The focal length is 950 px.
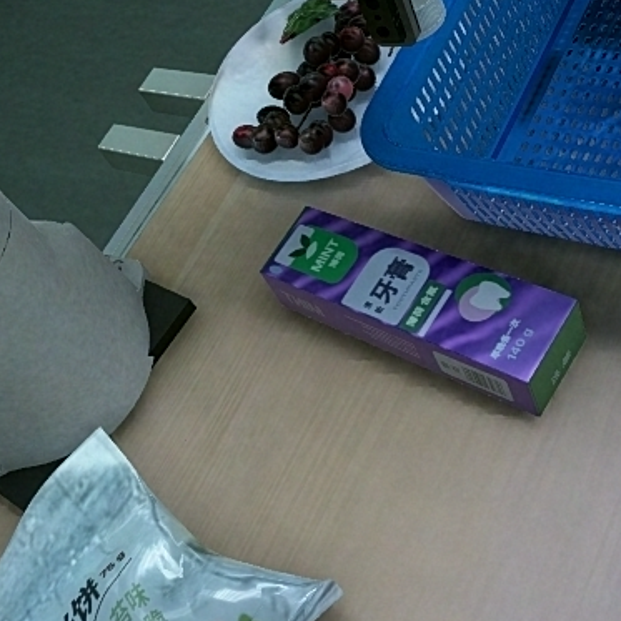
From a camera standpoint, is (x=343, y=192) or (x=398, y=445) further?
(x=343, y=192)

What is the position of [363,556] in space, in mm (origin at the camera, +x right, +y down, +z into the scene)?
(28, 131, 510)

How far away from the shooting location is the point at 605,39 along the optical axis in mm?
643

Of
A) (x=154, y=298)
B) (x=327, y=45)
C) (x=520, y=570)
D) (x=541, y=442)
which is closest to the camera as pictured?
(x=520, y=570)

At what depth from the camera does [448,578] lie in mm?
488

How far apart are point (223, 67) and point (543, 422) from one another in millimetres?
401

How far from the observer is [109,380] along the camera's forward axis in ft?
1.95

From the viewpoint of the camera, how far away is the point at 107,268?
0.62 m

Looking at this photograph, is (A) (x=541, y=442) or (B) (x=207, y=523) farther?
(B) (x=207, y=523)

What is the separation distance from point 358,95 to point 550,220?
0.745 feet

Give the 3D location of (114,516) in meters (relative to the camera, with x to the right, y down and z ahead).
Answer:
(-0.112, 0.117, 0.541)

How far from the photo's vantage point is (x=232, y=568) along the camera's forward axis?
49.5 cm

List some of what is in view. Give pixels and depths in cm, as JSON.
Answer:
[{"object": "purple toothpaste box", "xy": [450, 300], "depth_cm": 52.8}, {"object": "blue basket", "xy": [528, 187], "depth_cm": 47.0}]

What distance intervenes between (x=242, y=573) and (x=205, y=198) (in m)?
0.31

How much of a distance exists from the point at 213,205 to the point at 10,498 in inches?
9.76

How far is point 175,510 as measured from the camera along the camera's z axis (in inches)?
22.30

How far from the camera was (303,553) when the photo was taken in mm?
523

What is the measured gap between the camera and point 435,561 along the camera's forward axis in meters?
0.49
